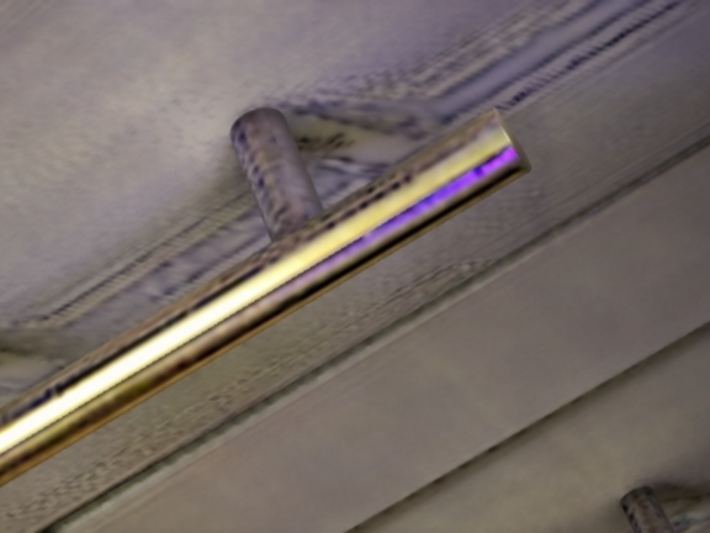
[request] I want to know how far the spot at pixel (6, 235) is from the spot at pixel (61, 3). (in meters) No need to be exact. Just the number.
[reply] 0.05
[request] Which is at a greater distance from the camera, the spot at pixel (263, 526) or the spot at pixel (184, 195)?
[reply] spot at pixel (263, 526)
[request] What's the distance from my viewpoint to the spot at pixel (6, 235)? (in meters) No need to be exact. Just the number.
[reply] 0.28
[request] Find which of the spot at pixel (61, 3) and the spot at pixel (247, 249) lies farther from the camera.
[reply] spot at pixel (247, 249)
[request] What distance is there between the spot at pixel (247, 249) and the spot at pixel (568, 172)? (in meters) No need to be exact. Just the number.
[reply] 0.06
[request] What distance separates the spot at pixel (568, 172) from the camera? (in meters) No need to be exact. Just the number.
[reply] 0.32
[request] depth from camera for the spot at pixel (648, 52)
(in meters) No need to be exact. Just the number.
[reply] 0.30
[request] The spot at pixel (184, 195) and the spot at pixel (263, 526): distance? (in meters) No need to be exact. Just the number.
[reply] 0.13
